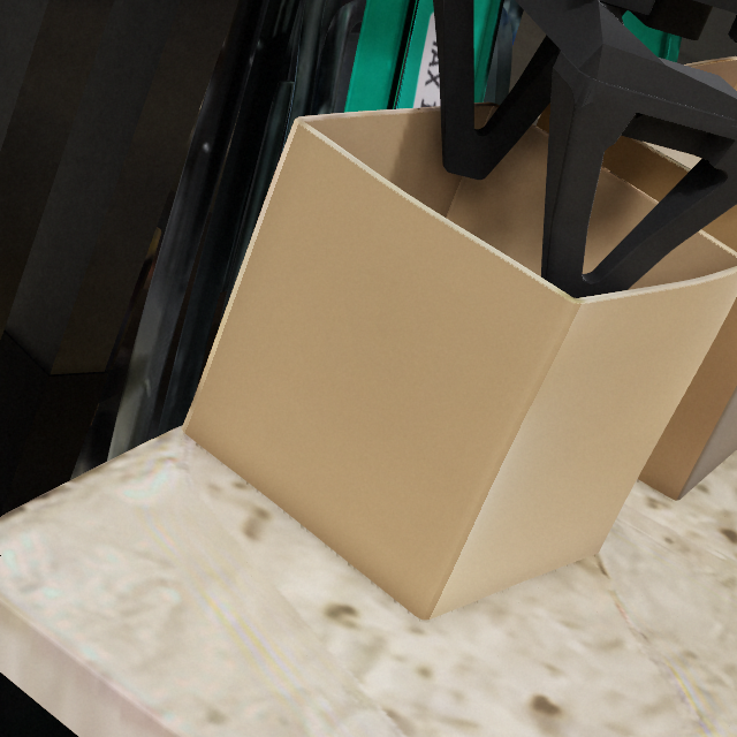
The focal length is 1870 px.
Input: So how far is point (382,533) from point (369,4)? Measure in inches.
Output: 53.1
Input: So how far is point (47,294) from point (355,264)? Measure in inches.
Output: 28.4
Input: So how far is point (454,270) from point (720,135)? Measure in inches.
Output: 3.2
